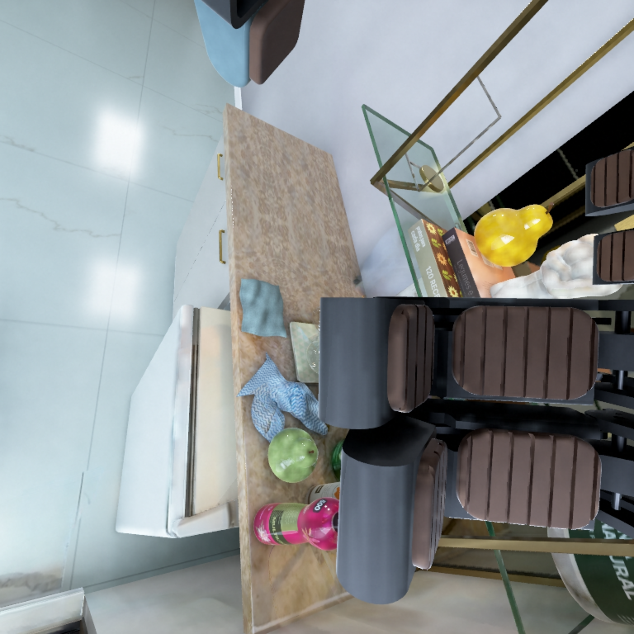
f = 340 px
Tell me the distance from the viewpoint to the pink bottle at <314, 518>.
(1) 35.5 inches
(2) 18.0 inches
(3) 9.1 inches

2

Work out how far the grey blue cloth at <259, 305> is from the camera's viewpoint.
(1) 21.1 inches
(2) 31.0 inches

2

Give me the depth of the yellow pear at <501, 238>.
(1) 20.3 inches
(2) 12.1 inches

1

